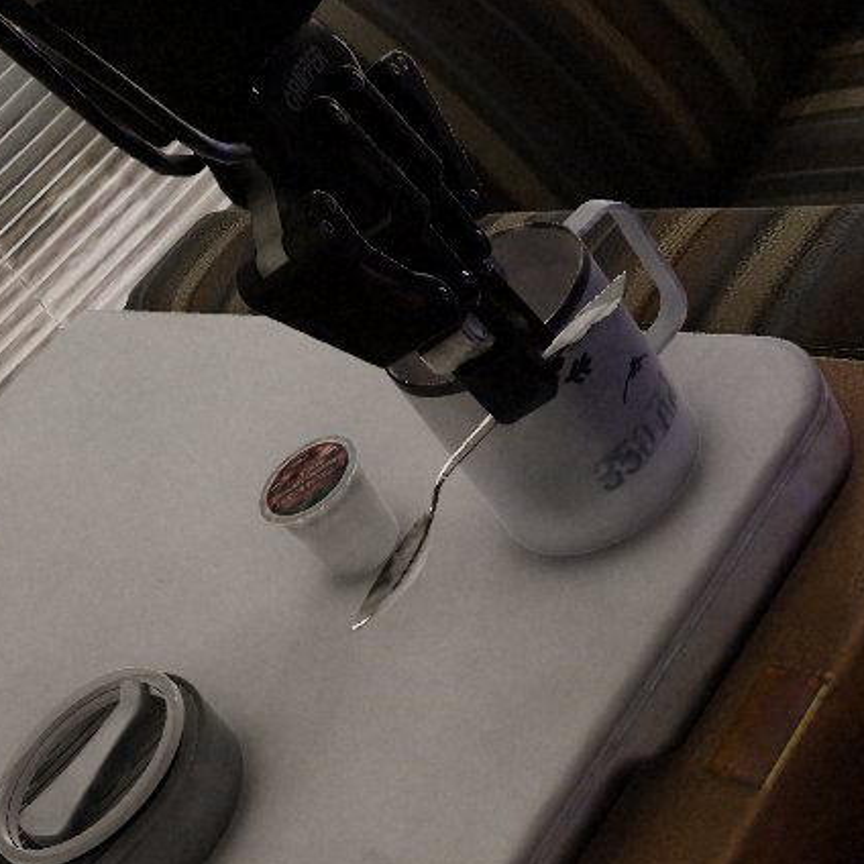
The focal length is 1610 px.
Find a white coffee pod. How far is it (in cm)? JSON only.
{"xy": [316, 473], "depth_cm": 68.4}
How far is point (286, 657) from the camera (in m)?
0.683
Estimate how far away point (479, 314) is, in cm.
44.7
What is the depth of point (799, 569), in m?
0.605
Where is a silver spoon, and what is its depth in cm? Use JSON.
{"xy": [412, 563], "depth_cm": 50.1}
